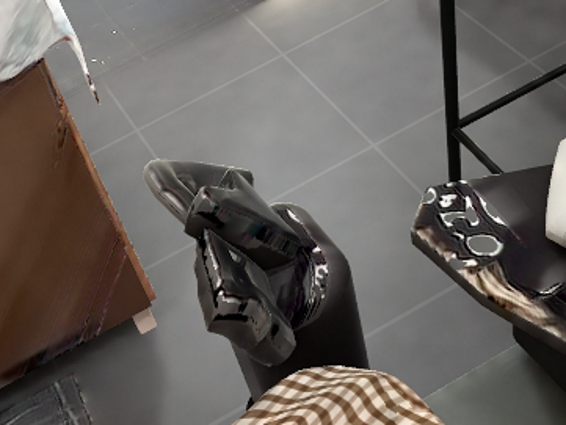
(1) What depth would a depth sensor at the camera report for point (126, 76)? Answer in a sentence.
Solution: From where the picture was taken, point (126, 76) is about 2.58 meters away.
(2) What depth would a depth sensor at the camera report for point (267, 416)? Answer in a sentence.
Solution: From where the picture was taken, point (267, 416) is about 1.08 meters away.
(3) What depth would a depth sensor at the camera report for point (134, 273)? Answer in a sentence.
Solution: From where the picture was taken, point (134, 273) is about 1.79 meters away.
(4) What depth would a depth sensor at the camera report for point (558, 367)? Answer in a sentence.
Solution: From where the picture was taken, point (558, 367) is about 1.03 meters away.
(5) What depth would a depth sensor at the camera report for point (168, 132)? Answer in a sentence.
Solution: From where the picture was taken, point (168, 132) is about 2.39 meters away.
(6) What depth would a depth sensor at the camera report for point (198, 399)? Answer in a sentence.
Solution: From where the picture was taken, point (198, 399) is about 1.84 meters away.
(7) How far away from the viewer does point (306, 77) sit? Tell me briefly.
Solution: The camera's distance to point (306, 77) comes out to 2.43 meters.
